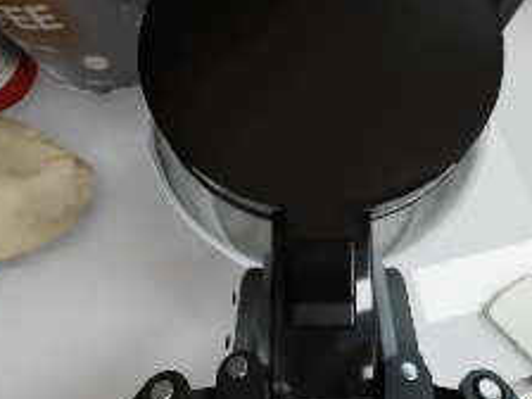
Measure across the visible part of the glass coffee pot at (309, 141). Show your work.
Physical size ≈ 11.0 cm
Opposite edges: (145, 104), (446, 224)
Size in pixels = √((446 - 145)² + (224 - 104)²) = 324 px
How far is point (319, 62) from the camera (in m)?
0.113
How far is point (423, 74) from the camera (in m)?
0.112
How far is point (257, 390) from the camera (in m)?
0.091
